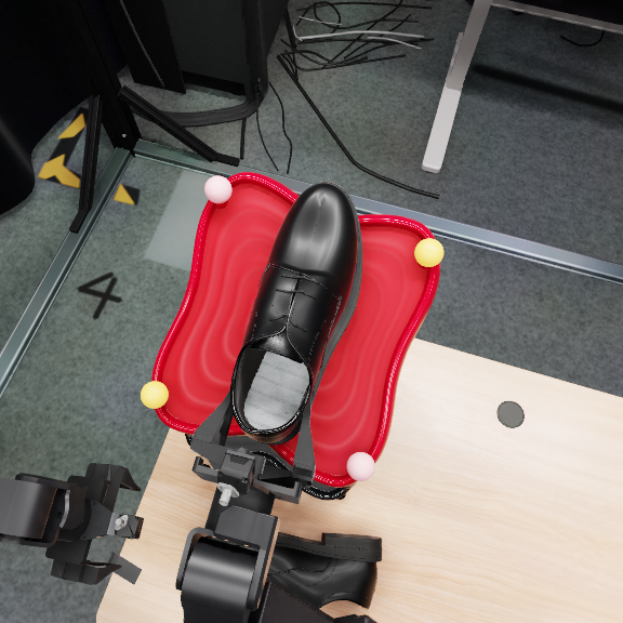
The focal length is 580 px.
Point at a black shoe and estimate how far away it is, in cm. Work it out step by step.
Location: (293, 354)
Edge pixels: (255, 440), (345, 190)
Size in the image = √((345 − 255)² + (440 − 190)²) = 266 px
Physical size ≈ 27.1 cm
Distance = focal length × physical size / size in the image = 580 × 27.1 / 266 = 59.1 cm
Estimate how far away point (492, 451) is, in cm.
97.0
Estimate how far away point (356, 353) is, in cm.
65.4
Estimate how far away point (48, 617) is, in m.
1.492
